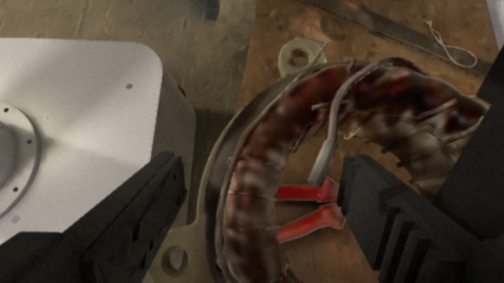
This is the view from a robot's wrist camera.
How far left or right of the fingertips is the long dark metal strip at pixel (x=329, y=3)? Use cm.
right 9.4
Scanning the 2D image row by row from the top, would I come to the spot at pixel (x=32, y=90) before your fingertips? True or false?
true
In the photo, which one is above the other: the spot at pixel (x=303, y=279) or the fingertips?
the fingertips
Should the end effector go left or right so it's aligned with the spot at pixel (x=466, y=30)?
right
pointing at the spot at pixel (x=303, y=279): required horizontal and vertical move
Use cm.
right 4.3; down 17.0
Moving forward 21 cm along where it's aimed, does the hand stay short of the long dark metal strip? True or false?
true
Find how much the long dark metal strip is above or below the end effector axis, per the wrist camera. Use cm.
up 10.3
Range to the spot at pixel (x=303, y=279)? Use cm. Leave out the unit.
22.4
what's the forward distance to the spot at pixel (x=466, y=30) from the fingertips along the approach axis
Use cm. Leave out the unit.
27.7
